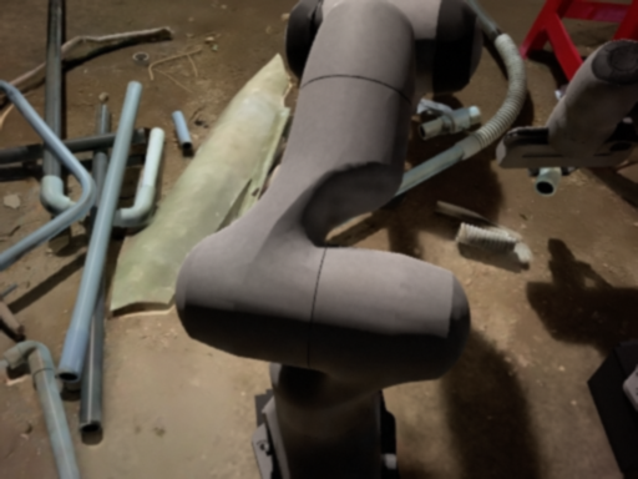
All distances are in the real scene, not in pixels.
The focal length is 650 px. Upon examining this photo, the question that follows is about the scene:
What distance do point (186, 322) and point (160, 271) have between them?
21.06 inches

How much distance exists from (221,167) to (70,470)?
2.012 ft

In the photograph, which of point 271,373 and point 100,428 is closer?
point 271,373

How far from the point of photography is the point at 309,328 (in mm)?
514

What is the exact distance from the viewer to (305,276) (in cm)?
52.0

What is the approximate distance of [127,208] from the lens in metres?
1.135

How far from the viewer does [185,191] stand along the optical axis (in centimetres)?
120.0

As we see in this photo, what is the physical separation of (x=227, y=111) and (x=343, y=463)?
0.839m

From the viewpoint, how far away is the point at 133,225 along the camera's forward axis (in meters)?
1.134

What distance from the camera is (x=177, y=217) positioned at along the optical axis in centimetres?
115.0

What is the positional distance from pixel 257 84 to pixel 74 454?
32.96 inches

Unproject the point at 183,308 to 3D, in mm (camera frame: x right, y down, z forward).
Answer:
(-113, 58, 537)

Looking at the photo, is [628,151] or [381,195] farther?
[628,151]

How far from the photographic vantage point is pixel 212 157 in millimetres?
1257

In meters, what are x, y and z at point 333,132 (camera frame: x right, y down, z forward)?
(0.012, -0.091, 0.552)

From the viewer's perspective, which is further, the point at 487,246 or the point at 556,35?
the point at 556,35

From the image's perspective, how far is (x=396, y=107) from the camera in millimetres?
573
